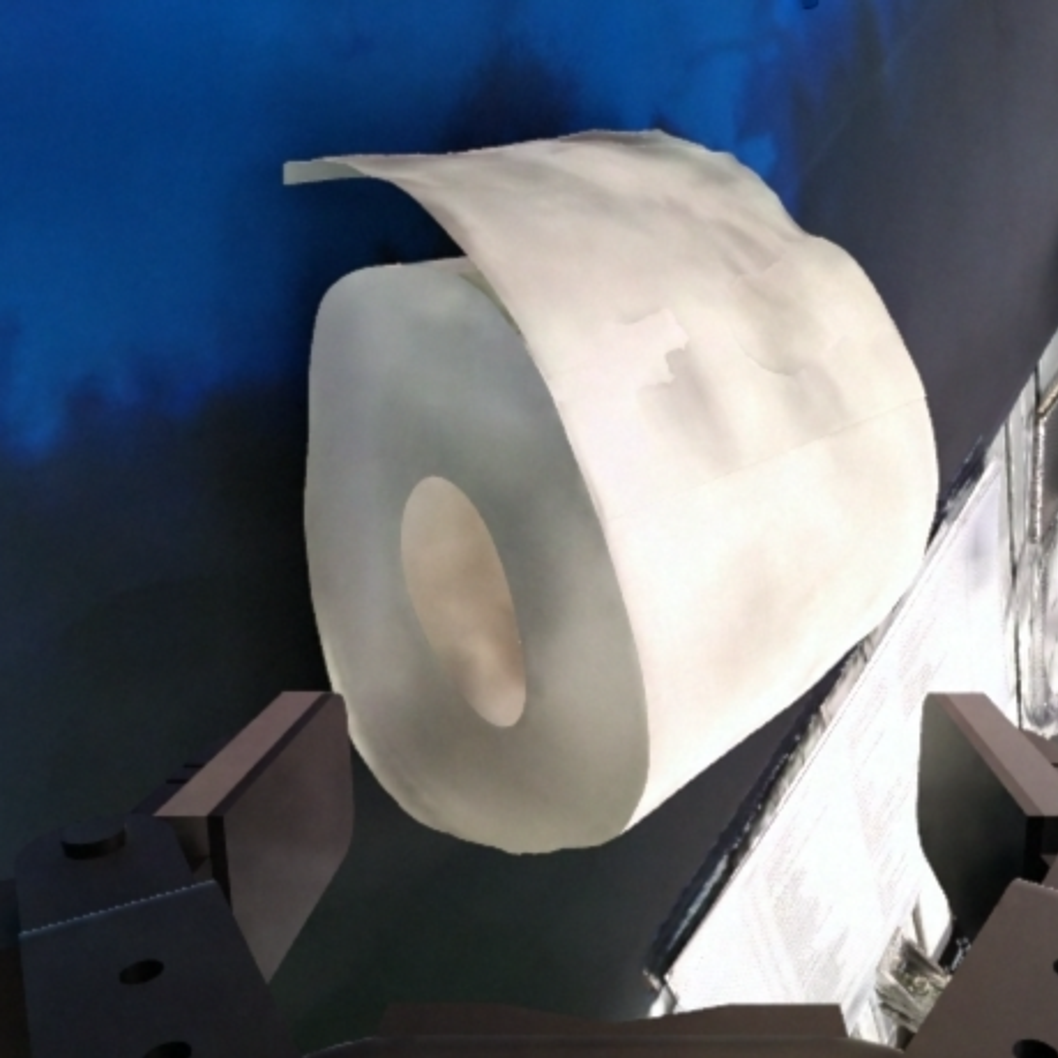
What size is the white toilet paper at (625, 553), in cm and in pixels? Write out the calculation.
True size ≈ 13.1 cm
Endpoints: (582, 131), (652, 808)
Apparent size = √((652 - 582)² + (808 - 131)²) = 681 px
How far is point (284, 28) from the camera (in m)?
0.184
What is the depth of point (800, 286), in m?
0.210
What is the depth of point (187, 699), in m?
0.201
